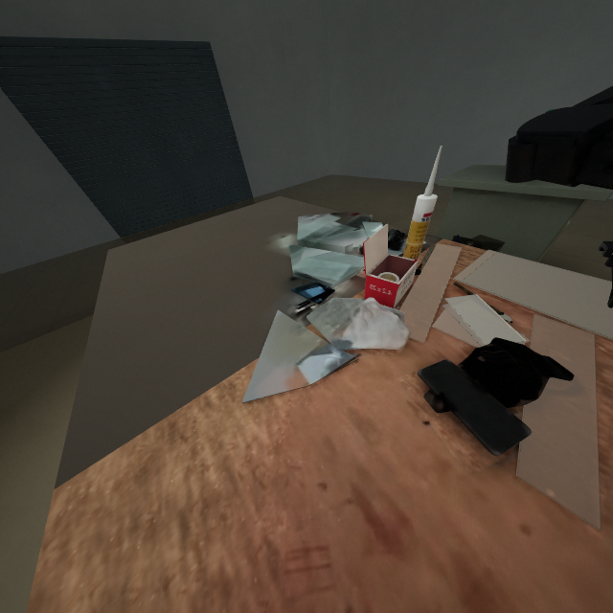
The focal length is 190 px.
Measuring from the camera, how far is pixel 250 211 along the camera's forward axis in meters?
1.39

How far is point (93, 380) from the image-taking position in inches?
18.94

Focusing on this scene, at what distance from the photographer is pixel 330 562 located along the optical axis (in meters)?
0.24

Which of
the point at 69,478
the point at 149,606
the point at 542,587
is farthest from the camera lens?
the point at 69,478

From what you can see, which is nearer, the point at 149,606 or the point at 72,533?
the point at 149,606

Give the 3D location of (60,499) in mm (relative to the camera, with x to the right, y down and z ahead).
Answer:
(-404, 318, 317)

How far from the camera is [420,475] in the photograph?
285mm

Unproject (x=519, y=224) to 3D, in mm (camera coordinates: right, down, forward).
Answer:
(1606, -617, 1449)

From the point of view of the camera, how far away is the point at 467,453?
29.6 centimetres

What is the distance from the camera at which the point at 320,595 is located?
223mm

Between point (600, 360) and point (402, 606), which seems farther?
point (600, 360)

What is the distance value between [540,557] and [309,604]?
0.892 ft

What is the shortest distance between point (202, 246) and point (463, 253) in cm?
116.7

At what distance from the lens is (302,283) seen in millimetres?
674

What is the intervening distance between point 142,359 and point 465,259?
3.396ft

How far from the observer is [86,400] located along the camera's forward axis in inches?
17.42

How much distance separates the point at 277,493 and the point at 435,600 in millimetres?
206

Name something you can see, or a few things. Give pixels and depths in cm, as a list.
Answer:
- long flat beige strip (422, 305): 52.3 cm
- dark phone (472, 399): 32.2 cm
- grey triangular pane (283, 365): 44.2 cm
- large flat beige sheet (580, 307): 45.0 cm
- clear plastic bag (339, 323): 48.3 cm
